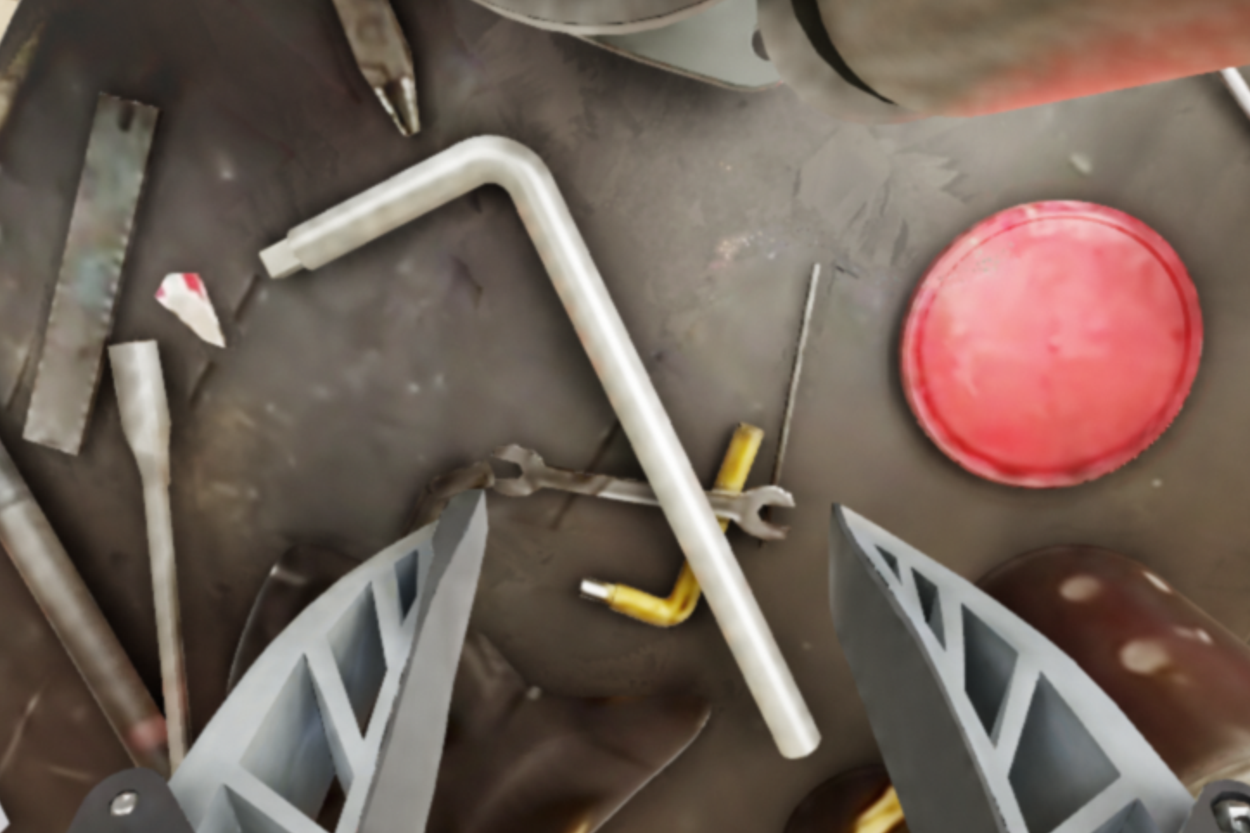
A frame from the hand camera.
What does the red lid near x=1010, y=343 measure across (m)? roughly 0.11 m
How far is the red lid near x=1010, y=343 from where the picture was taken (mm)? roughly 354 mm
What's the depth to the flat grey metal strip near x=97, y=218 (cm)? roughly 36 cm
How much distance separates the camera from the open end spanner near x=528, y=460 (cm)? roughly 38 cm
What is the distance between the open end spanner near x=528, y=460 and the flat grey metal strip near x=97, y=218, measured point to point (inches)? roughly 8 in
